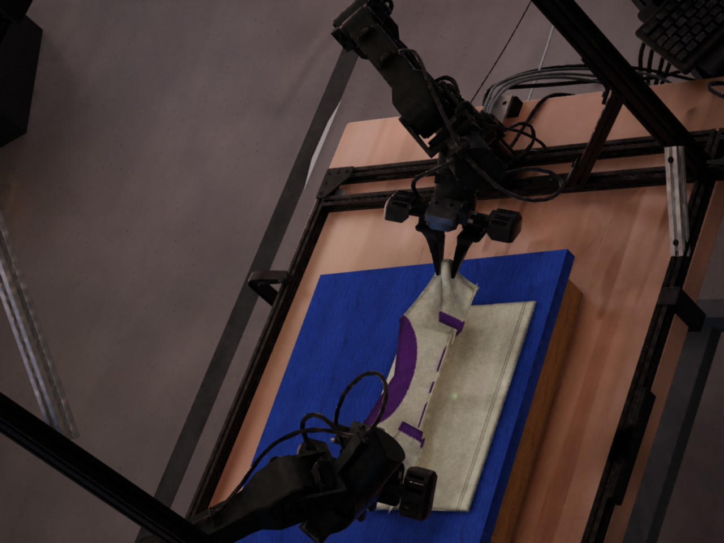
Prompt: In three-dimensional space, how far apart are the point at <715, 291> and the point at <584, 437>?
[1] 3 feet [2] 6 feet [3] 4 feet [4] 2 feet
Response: [3]

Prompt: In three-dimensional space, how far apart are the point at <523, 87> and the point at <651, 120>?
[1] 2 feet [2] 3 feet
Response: [1]

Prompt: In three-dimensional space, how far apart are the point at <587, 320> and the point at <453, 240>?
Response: 1 foot

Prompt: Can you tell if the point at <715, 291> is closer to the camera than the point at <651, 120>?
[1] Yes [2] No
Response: [2]

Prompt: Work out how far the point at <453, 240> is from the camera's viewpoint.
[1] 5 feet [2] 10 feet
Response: [2]

